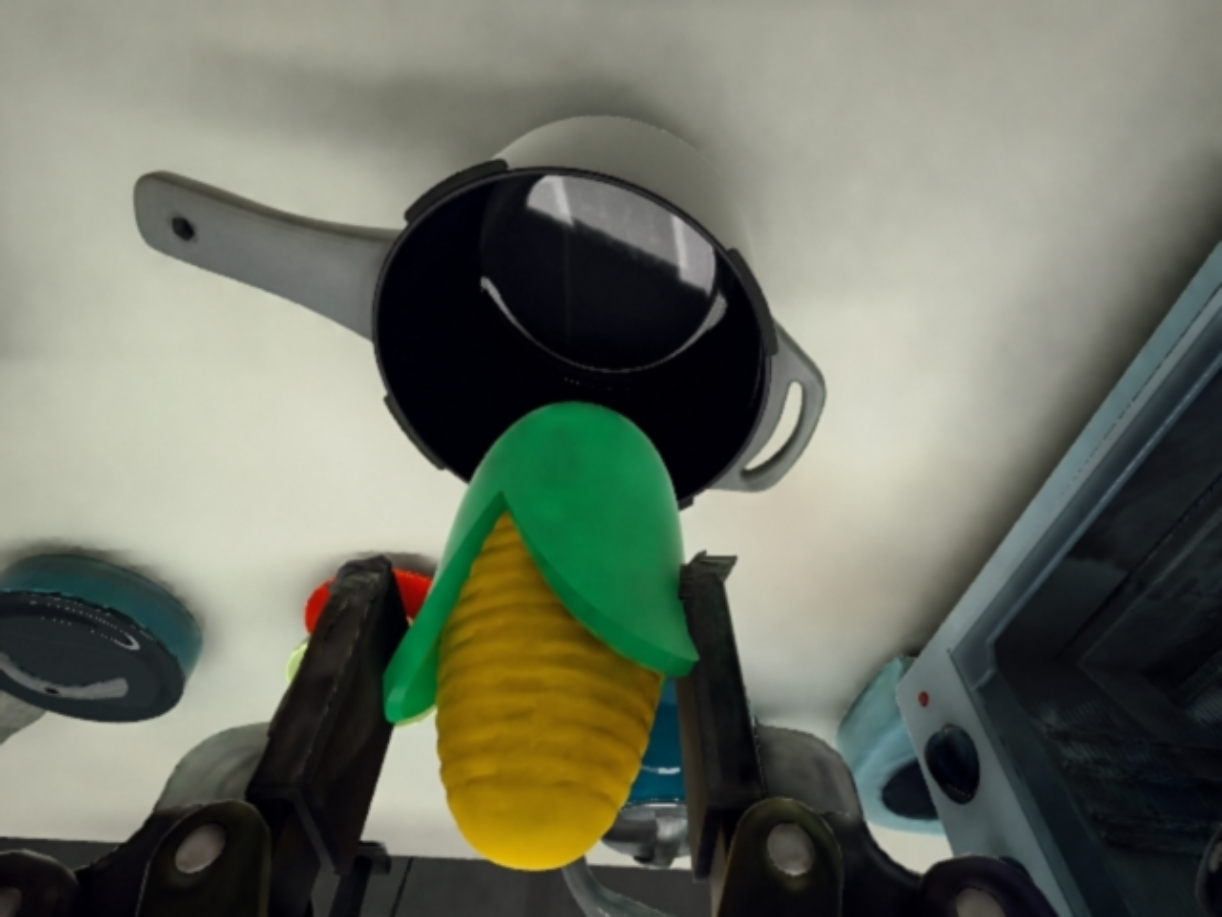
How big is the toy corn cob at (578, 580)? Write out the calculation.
Actual span ≈ 6.7 cm
Edge pixels: (457, 825), (648, 441)
Span in pixels = √((648 − 457)² + (825 − 441)²) = 429 px
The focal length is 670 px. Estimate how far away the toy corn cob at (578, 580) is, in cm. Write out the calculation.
Distance from the camera = focal length × actual span / span in pixels = 670 × 6.7 / 429 = 10.5 cm
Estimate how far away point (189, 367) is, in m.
0.287
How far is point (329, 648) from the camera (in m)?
0.095
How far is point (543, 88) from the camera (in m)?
0.224
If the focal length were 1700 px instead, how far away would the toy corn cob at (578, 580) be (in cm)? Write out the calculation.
Distance from the camera = focal length × actual span / span in pixels = 1700 × 6.7 / 429 = 26.6 cm
